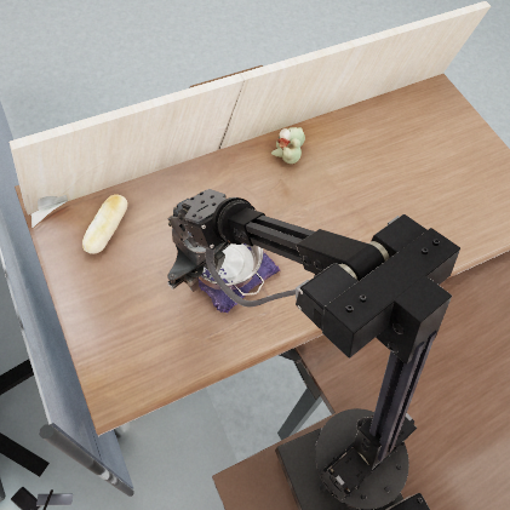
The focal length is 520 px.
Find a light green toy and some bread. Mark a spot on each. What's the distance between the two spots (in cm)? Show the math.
Light green toy: at (290, 143), depth ≈ 85.5 cm
Bread: at (105, 225), depth ≈ 75.0 cm
Offset in the image plane ≈ 30.3 cm
Depth offset = 85.5 − 75.0 = 10.5 cm
Straight-line distance = √(offset in the image plane² + depth offset²) = √(30.3² + 10.5²) = 32.1 cm
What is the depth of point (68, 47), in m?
1.97
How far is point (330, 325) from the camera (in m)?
0.34
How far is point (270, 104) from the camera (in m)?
0.84
